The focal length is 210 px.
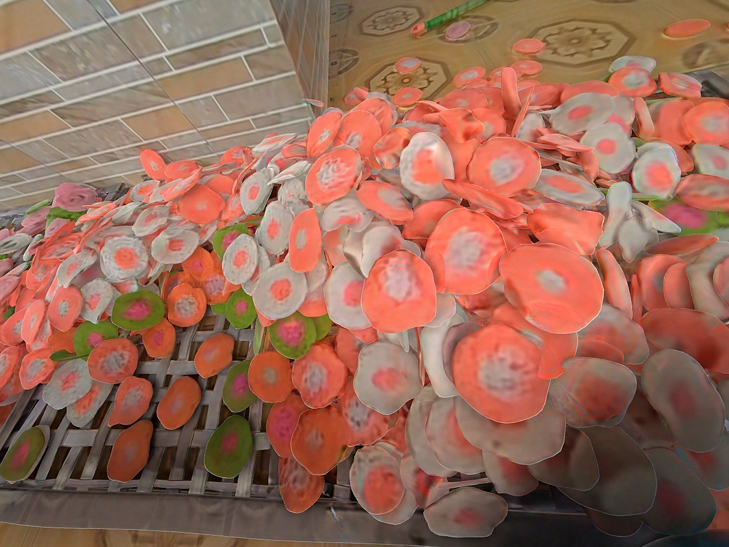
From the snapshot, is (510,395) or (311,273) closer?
(510,395)

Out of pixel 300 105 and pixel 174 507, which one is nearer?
pixel 174 507

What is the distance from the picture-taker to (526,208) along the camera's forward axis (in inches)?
7.37

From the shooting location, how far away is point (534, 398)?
0.530 ft

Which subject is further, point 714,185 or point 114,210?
point 114,210

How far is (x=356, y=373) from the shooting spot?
0.22 m

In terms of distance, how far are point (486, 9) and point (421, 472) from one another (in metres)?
1.13

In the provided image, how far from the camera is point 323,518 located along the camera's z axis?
0.719 ft

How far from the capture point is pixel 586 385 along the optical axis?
0.519 feet

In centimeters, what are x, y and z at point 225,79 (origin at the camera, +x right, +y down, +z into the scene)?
(-24.5, -34.2, 37.8)

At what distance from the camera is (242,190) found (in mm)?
339

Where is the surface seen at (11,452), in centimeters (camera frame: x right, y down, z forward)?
(-49.8, 25.2, 30.2)

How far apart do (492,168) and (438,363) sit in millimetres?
212

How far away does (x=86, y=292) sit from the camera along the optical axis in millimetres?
321

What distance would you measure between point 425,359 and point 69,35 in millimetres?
671

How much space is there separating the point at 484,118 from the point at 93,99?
0.68 m

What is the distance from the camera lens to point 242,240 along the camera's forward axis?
28.9 cm
